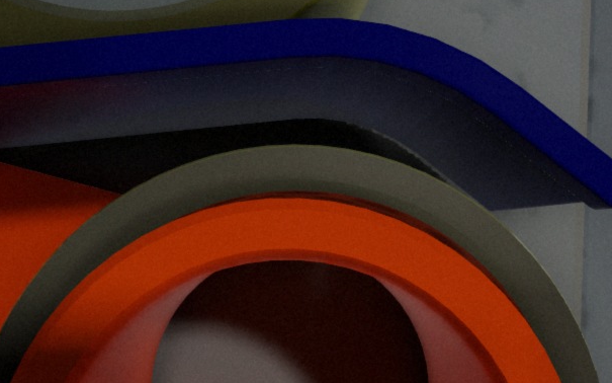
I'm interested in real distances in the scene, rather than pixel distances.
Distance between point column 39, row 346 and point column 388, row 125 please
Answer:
2.9 in
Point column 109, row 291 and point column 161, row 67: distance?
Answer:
1.1 in
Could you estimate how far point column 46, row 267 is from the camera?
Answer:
3.3 in
